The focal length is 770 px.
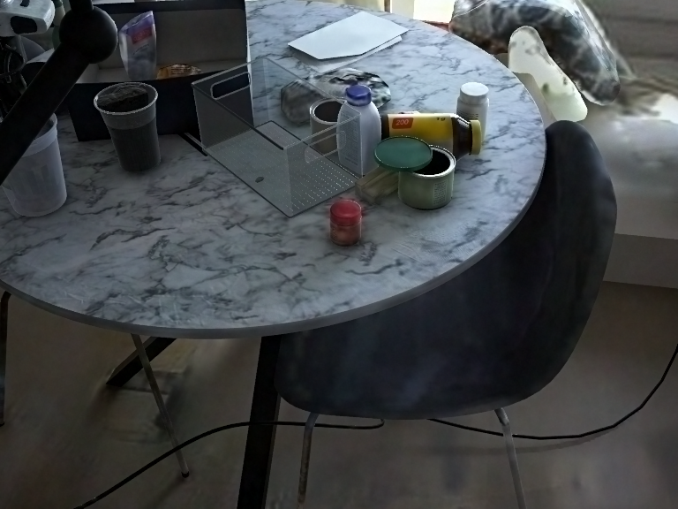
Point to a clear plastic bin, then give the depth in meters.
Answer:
(299, 131), 1.301 meters

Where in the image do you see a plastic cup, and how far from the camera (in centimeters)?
[134, 110], 116.2 centimeters

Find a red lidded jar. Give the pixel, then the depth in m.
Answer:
(346, 237), 1.086 m

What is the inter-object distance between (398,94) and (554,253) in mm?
422

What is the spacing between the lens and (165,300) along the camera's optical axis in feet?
3.361

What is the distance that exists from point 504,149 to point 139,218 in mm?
604

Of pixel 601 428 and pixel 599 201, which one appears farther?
pixel 601 428

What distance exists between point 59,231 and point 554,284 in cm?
77.0

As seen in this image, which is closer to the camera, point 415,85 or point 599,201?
point 599,201

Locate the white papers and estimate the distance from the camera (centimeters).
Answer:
(357, 41), 157.9 centimeters

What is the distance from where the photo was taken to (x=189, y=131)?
52.60 inches

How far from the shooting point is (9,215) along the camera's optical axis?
117.1 centimetres

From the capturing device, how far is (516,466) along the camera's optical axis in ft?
4.408

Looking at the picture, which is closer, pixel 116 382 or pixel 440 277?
pixel 440 277

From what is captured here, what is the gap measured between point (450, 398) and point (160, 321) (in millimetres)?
514

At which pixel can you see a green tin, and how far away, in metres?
[411,194], 1.152 metres

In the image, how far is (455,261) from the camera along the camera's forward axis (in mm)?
1074

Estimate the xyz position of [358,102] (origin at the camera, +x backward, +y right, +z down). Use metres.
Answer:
(-1.160, 0.030, -0.230)

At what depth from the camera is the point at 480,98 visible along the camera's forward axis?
123.9cm

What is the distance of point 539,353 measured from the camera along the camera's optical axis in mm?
1224

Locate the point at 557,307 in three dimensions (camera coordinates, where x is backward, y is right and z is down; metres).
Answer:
(-1.197, 0.340, 0.082)

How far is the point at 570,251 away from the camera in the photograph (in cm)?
117.0
